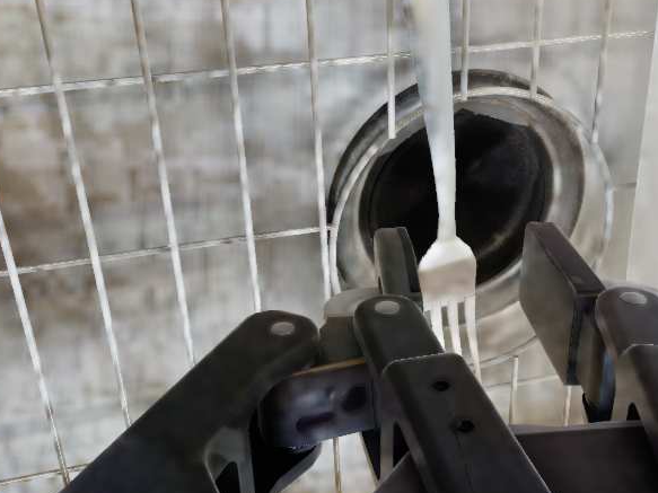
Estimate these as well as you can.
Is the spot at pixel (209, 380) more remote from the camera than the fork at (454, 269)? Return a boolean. False
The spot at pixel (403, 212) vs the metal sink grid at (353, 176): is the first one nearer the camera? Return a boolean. False
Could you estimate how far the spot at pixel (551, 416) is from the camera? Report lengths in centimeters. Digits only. 36.7
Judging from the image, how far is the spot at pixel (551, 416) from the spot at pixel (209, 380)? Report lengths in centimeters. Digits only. 30.1
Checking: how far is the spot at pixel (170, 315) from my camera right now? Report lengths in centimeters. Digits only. 29.6
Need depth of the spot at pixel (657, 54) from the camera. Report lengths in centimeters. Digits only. 24.6
